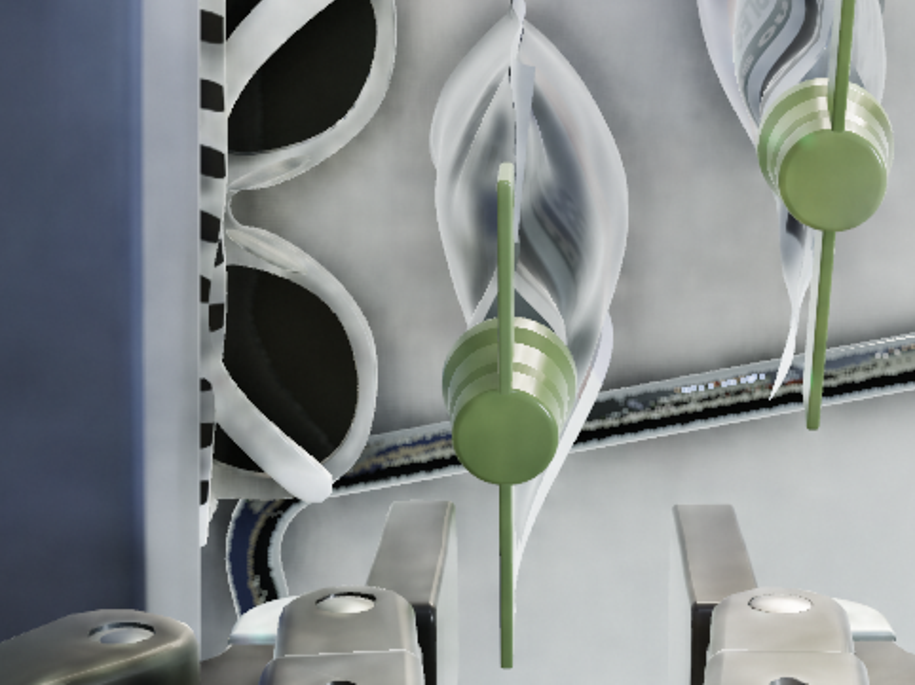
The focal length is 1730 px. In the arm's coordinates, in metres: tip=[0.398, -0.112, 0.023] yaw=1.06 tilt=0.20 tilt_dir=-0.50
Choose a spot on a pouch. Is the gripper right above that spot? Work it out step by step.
Pouch: at (541, 319)
Where the gripper would land: (562, 350)
Error right in the image ≈ -0.002 m
Error up in the image ≈ 0.018 m
Image right, in the arm's axes = (cos(yaw), sin(yaw)) = (cos(1.06), sin(1.06)) = (0.489, 0.872)
Image up, in the arm's axes = (-sin(yaw), cos(yaw)) = (-0.872, 0.489)
Move = error right · image right + error up · image up = -0.002 · (0.489, 0.872) + 0.018 · (-0.872, 0.489) = (-0.017, 0.007) m
Goal = tip + move = (0.398, -0.112) + (-0.017, 0.007) = (0.381, -0.105) m
Length of the move = √((-0.017)² + 0.007²) = 0.018 m
Lined up (within 0.02 m)? 0.018 < 0.02, so yes
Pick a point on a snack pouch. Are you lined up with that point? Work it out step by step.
Snack pouch: at (815, 50)
Where the gripper would land: (562, 350)
Error right in the image ≈ 0.034 m
Error up in the image ≈ 0.050 m
Image right, in the arm's axes = (cos(yaw), sin(yaw)) = (cos(1.06), sin(1.06)) = (0.489, 0.872)
Image up, in the arm's axes = (-sin(yaw), cos(yaw)) = (-0.872, 0.489)
Move = error right · image right + error up · image up = 0.034 · (0.489, 0.872) + 0.050 · (-0.872, 0.489) = (-0.027, 0.054) m
Goal = tip + move = (0.398, -0.112) + (-0.027, 0.054) = (0.371, -0.058) m
Length of the move = √((-0.027)² + 0.054²) = 0.060 m
Lined up (within 0.02 m)? 0.060 ≥ 0.02, so no
